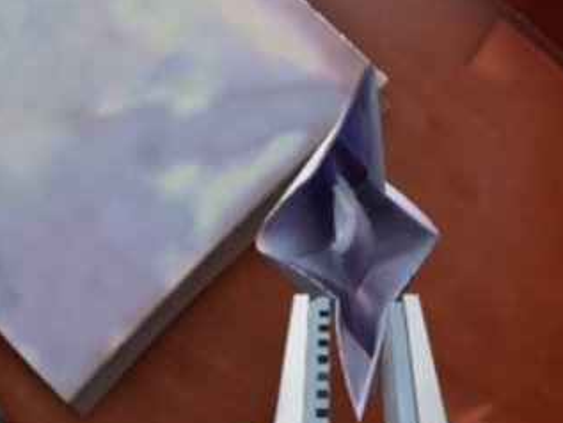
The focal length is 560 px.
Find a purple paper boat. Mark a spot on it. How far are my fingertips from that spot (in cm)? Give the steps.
Where the fingertips would meet: at (355, 337), depth ≈ 12.2 cm
Purple paper boat: at (343, 198), depth ≈ 12.3 cm
Forward = object depth - fingertip depth = 12.3 - 12.2 = 0.1 cm
Right of the fingertips ≈ -0.2 cm
Down from the fingertips ≈ -3.1 cm
Total distance = √(forward² + right² + down²) = √(0.1² + (-0.2)² + (-3.1)²) = 3.1 cm
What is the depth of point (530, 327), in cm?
21.3
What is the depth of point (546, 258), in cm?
21.1
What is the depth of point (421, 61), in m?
0.196
